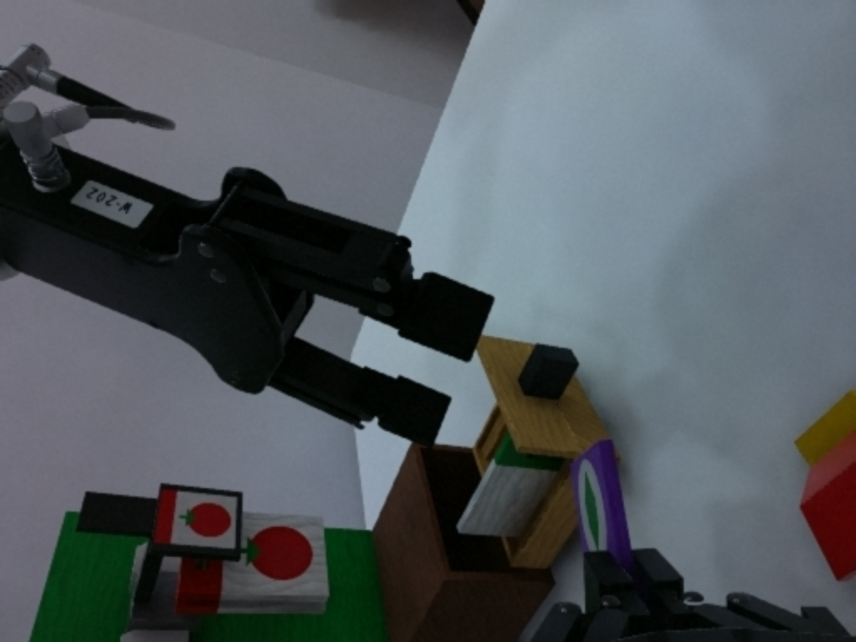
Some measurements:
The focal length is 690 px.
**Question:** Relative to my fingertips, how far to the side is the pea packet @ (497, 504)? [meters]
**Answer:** 0.014 metres to the left

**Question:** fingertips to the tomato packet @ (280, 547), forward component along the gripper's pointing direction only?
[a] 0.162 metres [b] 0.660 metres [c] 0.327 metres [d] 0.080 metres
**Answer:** a

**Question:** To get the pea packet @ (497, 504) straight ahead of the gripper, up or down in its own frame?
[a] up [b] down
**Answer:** b

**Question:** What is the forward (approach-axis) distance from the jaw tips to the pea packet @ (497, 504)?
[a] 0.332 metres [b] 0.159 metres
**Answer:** b

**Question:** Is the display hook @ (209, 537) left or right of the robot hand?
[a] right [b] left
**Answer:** b

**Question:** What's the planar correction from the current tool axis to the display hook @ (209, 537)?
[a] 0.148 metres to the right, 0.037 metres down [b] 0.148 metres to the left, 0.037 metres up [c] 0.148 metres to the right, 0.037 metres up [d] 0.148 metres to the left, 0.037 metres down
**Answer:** d

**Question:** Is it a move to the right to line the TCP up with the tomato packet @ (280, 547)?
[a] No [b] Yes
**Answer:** a

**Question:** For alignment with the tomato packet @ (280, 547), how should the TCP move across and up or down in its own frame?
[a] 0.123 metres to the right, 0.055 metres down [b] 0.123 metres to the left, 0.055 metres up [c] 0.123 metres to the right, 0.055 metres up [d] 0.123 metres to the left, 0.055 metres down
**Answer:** d

